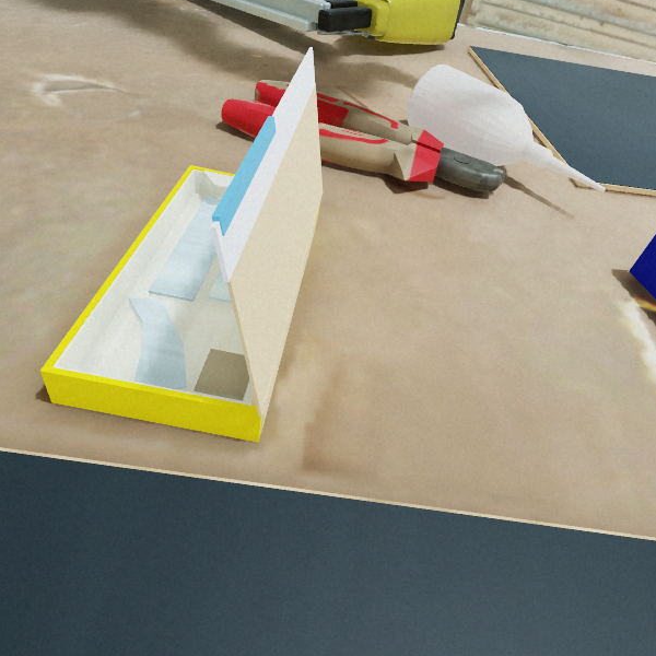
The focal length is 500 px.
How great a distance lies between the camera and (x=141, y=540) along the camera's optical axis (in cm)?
10.7

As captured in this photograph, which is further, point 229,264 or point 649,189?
point 649,189

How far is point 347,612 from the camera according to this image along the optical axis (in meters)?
0.10

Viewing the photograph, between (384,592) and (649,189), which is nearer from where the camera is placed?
(384,592)

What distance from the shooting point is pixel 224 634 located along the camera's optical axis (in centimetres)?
9.7

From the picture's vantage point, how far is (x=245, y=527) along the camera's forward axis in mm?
112

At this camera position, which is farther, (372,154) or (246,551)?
(372,154)

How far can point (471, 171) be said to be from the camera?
25.0 cm

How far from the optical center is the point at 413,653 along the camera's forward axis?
9.9cm

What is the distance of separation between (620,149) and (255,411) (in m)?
0.32

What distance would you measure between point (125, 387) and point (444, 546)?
0.09 meters

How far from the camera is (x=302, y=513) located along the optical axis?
116 mm

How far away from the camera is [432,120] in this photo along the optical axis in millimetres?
281

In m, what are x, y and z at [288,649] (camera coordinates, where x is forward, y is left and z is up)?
(0.096, 0.008, -0.061)

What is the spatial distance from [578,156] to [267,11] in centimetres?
25.8

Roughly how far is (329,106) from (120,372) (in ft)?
0.66

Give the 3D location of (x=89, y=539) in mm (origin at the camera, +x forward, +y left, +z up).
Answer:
(105, 50, -44)
